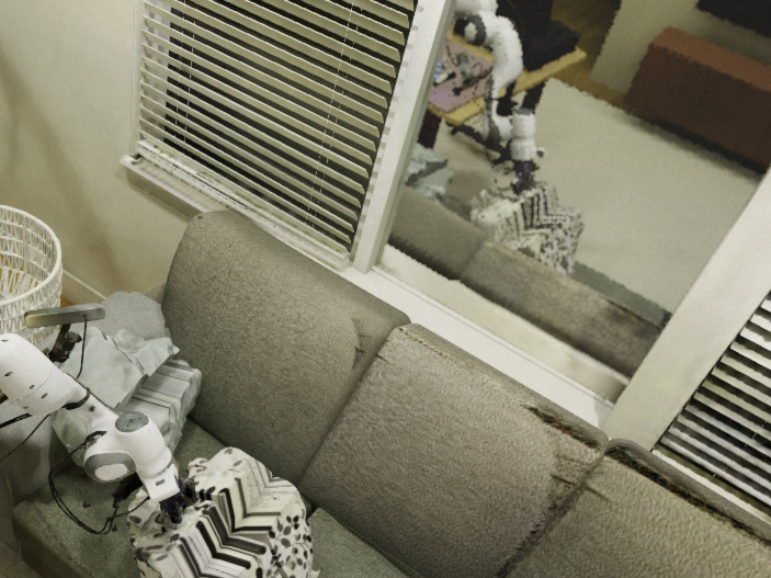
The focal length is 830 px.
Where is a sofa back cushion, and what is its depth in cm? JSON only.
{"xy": [281, 335], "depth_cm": 232.7}
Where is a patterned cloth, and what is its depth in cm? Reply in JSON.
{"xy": [213, 539], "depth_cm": 199.1}
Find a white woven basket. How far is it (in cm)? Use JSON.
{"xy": [50, 286], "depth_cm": 244.8}
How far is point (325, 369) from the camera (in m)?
2.295
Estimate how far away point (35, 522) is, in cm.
218.1
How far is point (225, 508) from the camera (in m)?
2.026
